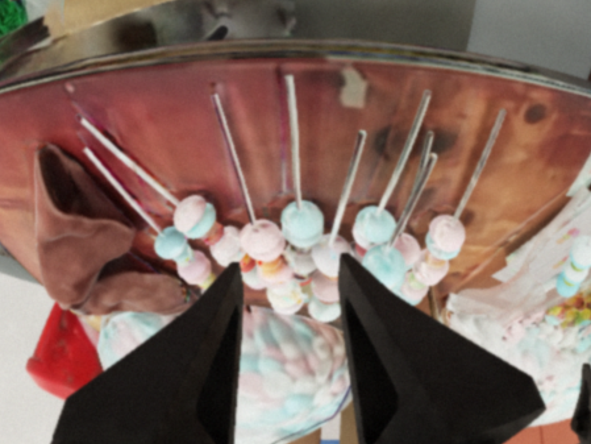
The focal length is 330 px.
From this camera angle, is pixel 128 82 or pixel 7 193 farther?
pixel 7 193

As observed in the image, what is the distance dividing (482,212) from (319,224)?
12.1cm

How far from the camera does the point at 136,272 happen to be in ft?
0.864

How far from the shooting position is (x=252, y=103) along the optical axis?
157 millimetres

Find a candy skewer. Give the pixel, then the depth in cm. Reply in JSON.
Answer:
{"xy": [385, 270], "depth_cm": 18.6}

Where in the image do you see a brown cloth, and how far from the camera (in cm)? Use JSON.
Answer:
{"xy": [108, 276], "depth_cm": 25.7}

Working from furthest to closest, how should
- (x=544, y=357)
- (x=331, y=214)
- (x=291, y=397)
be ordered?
(x=544, y=357)
(x=291, y=397)
(x=331, y=214)

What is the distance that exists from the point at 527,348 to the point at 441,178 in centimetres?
35.7

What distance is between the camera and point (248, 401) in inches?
11.00

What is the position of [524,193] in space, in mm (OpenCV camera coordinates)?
(162, -17, 191)

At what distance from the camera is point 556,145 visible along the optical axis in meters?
0.157

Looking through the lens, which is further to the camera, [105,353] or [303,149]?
[105,353]

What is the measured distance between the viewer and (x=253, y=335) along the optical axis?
0.981 feet

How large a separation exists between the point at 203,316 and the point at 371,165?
14.0 cm

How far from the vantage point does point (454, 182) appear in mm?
189

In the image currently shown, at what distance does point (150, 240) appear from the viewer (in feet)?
0.852

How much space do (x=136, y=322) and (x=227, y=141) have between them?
0.255 metres

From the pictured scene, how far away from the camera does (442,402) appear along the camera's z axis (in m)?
0.040

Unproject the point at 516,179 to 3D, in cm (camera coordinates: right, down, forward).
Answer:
(14.8, -2.5, 18.2)
